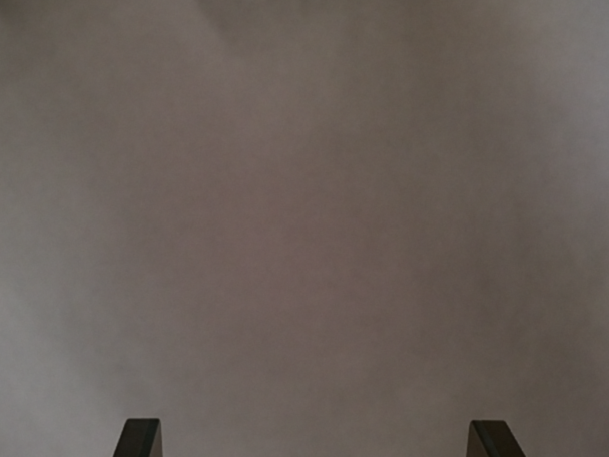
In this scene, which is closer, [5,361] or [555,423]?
[5,361]

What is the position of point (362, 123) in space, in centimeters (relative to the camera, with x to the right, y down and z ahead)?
(2.5, -4.6, 28.5)

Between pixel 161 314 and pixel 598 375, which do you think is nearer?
pixel 161 314

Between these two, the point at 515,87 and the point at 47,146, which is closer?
the point at 47,146

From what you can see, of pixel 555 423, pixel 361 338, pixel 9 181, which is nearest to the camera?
pixel 9 181

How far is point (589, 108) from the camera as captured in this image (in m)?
0.303

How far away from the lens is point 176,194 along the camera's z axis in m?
0.273

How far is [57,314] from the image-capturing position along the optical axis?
268 millimetres

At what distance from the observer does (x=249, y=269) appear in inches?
11.06

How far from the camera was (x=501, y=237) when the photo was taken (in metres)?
0.300

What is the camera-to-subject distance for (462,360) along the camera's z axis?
302 mm

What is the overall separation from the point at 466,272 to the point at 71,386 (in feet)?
0.601

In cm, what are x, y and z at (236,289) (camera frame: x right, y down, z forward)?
(-3.0, 2.7, 28.1)

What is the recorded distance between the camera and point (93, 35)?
262mm

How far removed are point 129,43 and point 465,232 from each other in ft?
0.556

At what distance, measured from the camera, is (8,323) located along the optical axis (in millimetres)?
265

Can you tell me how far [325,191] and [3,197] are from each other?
5.36 inches

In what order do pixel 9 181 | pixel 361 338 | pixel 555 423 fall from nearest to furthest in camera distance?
1. pixel 9 181
2. pixel 361 338
3. pixel 555 423

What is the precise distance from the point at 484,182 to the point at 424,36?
7.1cm

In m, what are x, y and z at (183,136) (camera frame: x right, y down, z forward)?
(-0.052, -0.039, 0.271)

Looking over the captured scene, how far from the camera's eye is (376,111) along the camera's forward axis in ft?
0.936

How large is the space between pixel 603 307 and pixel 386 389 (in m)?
0.112

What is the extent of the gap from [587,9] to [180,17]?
184 mm
